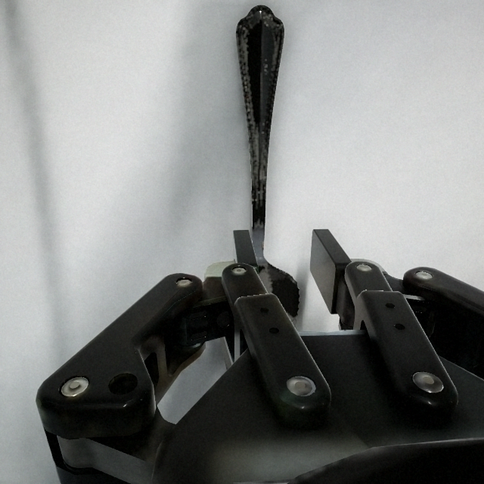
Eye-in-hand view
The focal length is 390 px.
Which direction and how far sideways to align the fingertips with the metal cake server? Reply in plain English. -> Roughly 0.8 centimetres to the left.
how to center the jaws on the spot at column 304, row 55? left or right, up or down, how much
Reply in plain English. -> 1.3 centimetres to the right and 8.2 centimetres up, roughly.
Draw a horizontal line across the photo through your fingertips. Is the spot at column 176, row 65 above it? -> Yes.
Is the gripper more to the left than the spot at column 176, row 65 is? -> no
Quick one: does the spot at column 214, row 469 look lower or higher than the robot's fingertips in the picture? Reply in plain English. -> In the picture, the spot at column 214, row 469 appears lower than the robot's fingertips.
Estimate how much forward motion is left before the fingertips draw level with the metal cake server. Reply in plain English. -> Around 2.3 centimetres forward.
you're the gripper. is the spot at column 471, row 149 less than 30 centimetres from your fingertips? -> yes
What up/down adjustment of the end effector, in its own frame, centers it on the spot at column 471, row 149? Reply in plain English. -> In the gripper's frame, the vertical correction needed to align with the spot at column 471, row 149 is 3.9 centimetres up.
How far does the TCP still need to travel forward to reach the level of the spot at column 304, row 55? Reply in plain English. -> 2.9 centimetres in the pointing direction.
